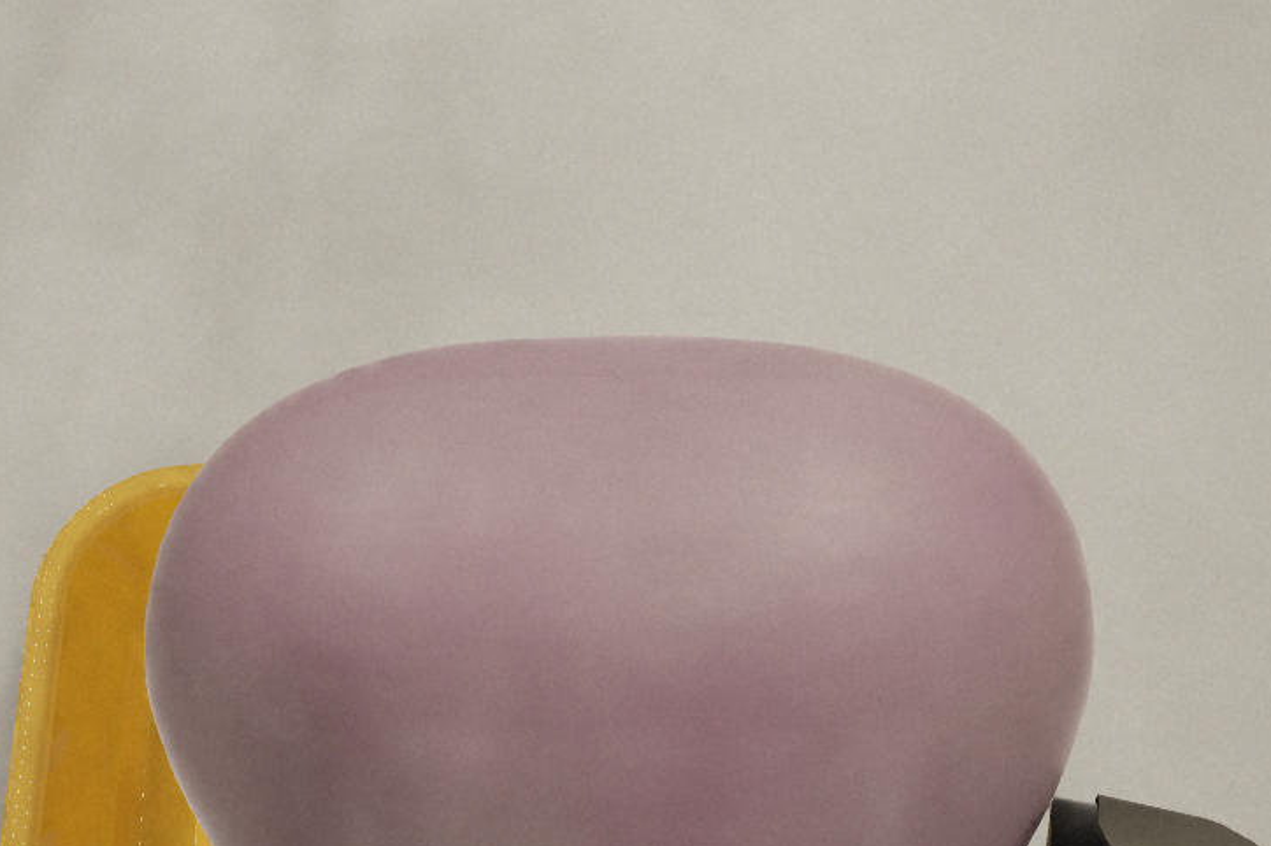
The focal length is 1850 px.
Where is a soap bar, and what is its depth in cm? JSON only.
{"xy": [515, 560], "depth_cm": 8.8}
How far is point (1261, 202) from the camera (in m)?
0.409
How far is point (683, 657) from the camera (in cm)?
8.8
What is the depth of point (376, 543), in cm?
8.9
